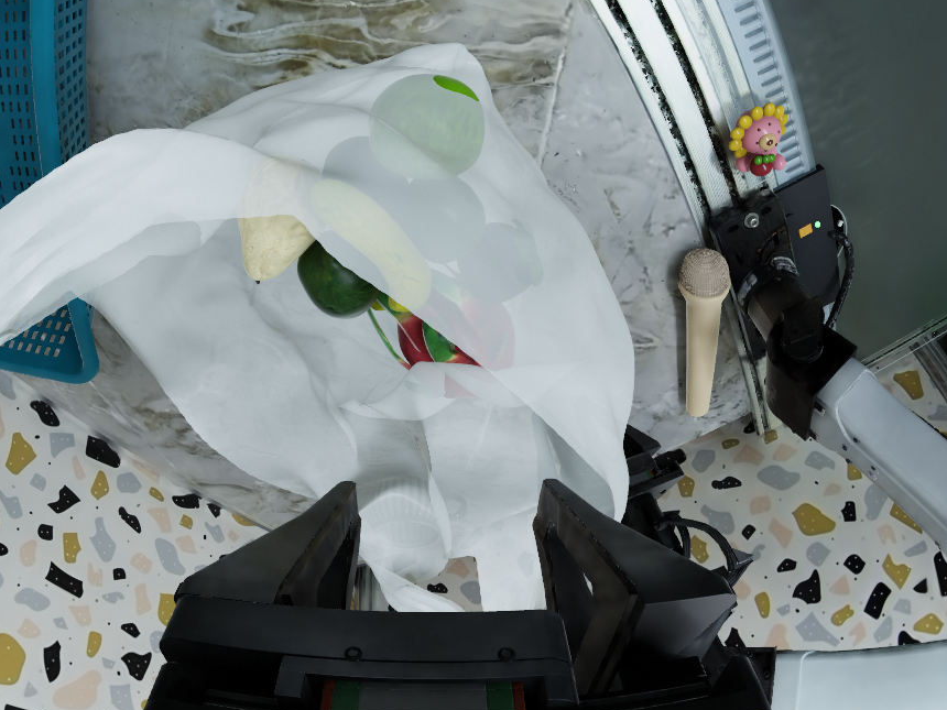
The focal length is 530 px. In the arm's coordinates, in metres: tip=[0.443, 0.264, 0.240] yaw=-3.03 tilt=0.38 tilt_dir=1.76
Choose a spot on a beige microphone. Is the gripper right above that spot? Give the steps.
Beige microphone: at (710, 291)
Where the gripper would land: (432, 176)
Offset right in the picture ≈ 0.240 m
Offset up in the picture ≈ -0.104 m
Picture right, in the arm's axes = (cos(yaw), sin(yaw)) = (cos(-3.03), sin(-3.03)) = (-0.994, -0.111)
Picture up, in the arm's axes = (-sin(yaw), cos(yaw)) = (0.111, -0.994)
Move = offset right × picture right + offset up × picture up = 0.240 × (-0.994, -0.111) + (-0.104) × (0.111, -0.994) = (-0.250, 0.077) m
Target = tip + move = (0.443, 0.264) + (-0.250, 0.077) = (0.193, 0.341) m
Distance to move = √((-0.250)² + 0.077²) = 0.262 m
Lined up (within 0.02 m)? 0.262 ≥ 0.02, so no
